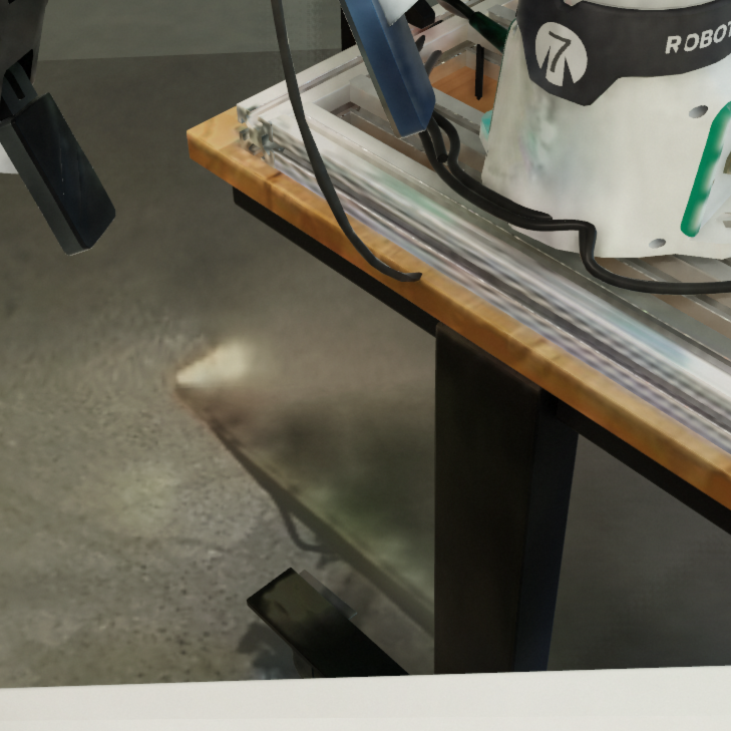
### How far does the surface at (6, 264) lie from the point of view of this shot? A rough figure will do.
Around 197 cm.

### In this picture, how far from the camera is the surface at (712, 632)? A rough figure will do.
Approximately 145 cm.

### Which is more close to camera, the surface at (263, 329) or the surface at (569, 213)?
Looks like the surface at (569, 213).

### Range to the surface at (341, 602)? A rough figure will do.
About 131 cm.

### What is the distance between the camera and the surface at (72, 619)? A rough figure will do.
Estimated at 145 cm.

